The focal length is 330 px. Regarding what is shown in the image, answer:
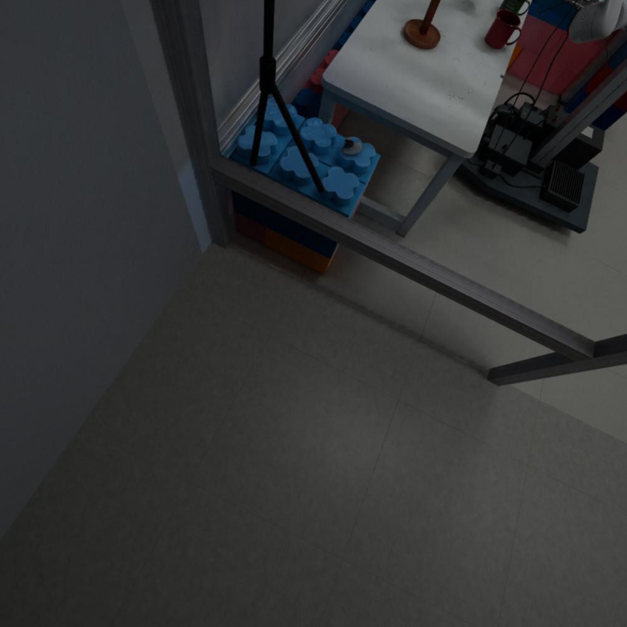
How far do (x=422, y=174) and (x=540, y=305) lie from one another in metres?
0.916

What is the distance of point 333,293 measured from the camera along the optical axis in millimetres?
1474

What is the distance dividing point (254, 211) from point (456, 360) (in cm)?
108.0

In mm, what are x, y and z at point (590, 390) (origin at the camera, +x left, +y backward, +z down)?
(-1285, -1518, 359)

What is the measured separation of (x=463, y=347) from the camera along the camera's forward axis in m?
1.489

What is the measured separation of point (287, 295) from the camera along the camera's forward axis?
1.437m

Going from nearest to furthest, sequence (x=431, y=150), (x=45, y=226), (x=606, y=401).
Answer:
(x=45, y=226) < (x=606, y=401) < (x=431, y=150)

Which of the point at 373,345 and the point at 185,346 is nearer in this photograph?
the point at 185,346

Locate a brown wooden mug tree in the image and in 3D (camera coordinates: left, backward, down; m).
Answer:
(415,29), at (-0.394, -1.268, -1.099)

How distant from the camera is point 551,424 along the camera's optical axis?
1434mm

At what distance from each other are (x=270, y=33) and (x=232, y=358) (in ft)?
3.357

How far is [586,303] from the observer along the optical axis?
1680 mm

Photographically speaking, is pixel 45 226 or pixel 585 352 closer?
pixel 45 226

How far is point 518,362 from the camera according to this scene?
1308 mm

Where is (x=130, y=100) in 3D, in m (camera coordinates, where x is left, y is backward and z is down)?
(0.393, -0.706, -0.458)

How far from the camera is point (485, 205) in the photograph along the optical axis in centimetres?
179.2

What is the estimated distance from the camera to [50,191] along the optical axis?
63.2 centimetres

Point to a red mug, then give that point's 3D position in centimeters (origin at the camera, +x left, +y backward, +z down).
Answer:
(500, 23), at (-72.1, -126.2, -111.8)

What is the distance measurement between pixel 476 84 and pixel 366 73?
1.427 feet

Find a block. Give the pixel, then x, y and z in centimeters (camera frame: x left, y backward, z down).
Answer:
[258,229], at (23.8, -140.7, -36.0)
